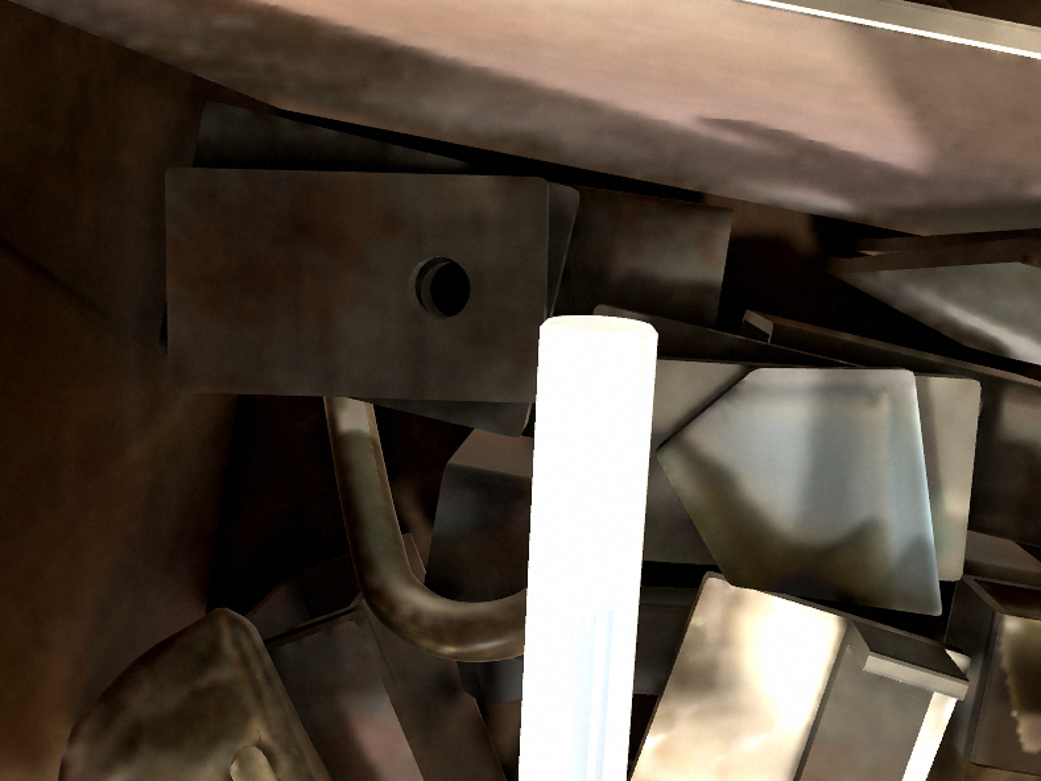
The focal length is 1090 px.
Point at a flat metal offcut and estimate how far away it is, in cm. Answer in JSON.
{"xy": [290, 300], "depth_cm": 15.5}
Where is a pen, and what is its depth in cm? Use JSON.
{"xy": [578, 669], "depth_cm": 9.6}
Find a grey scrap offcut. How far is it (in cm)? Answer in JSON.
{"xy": [806, 482], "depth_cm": 15.6}
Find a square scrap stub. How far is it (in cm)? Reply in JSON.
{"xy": [1028, 652], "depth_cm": 15.2}
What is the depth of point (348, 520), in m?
0.179
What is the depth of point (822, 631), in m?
0.159
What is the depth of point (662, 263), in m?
0.167
